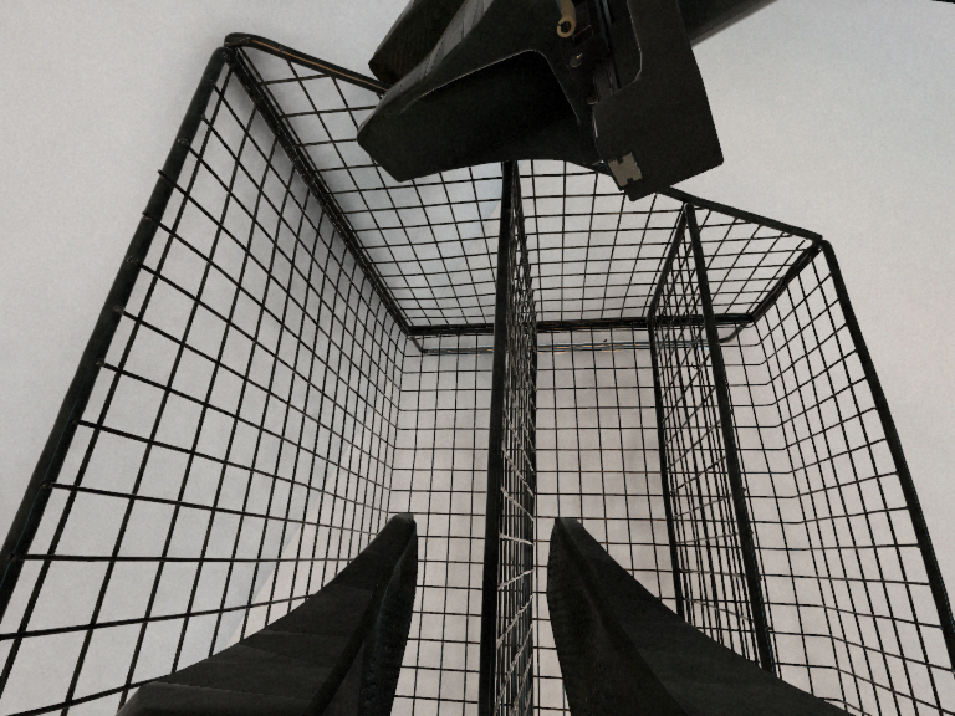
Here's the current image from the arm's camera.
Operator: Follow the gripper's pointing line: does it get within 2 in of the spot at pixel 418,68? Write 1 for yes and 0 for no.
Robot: 0
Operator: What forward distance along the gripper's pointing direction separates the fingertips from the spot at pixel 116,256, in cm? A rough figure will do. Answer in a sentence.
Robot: The remaining forward travel before the fingers are even with the spot at pixel 116,256 is 5 cm.
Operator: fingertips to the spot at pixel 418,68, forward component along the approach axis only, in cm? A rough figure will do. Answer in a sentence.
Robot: The remaining forward travel before the fingers are even with the spot at pixel 418,68 is 4 cm.
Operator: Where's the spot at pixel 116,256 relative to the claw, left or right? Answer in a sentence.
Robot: With the gripper as reference, the spot at pixel 116,256 sits to the left.
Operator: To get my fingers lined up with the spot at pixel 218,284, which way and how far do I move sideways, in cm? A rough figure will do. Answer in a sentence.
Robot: With respect to the gripper tips, the lateral displacement of the spot at pixel 218,284 is 11 cm left.
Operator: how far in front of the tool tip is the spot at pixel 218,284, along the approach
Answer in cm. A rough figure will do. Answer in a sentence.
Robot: Looking down the gripper's axis, the fingertips are behind the spot at pixel 218,284 by 8 cm.
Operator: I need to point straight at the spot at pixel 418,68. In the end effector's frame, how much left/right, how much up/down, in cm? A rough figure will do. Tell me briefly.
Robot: You'd move 2 cm left and 12 cm up.
